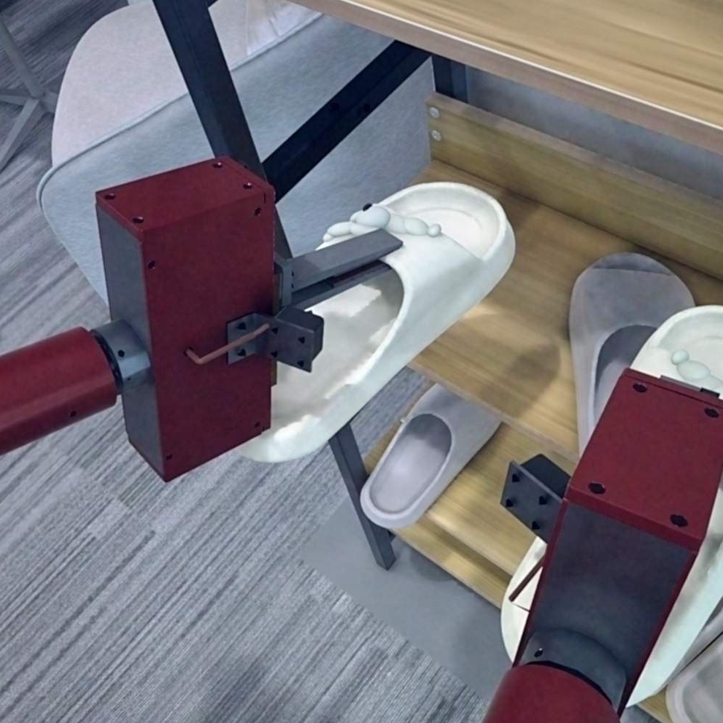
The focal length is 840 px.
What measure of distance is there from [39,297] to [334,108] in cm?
131.2

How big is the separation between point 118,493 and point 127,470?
0.048m

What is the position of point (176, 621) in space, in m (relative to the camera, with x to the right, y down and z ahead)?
(-0.306, 0.431, 1.387)

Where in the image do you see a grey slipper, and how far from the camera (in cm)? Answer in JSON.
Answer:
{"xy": [412, 461], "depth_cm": 111.9}

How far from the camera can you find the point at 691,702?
0.906m

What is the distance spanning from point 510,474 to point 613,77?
20.1 cm

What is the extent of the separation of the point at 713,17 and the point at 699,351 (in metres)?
0.185

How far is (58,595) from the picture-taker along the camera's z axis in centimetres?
144.5

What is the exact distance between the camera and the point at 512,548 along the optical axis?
1.054m

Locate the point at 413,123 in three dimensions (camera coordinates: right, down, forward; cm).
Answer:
(7.9, -36.3, 127.9)

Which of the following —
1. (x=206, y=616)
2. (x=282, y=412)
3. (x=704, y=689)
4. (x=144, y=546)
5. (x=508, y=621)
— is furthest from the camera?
(x=144, y=546)

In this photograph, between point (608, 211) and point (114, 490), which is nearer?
point (608, 211)

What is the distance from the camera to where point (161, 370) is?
0.419 metres

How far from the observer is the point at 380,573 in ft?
4.535

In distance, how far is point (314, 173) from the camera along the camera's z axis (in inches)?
49.72

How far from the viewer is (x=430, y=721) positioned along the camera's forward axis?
1243 mm

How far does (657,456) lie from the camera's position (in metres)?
0.277

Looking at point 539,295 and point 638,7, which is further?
point 539,295
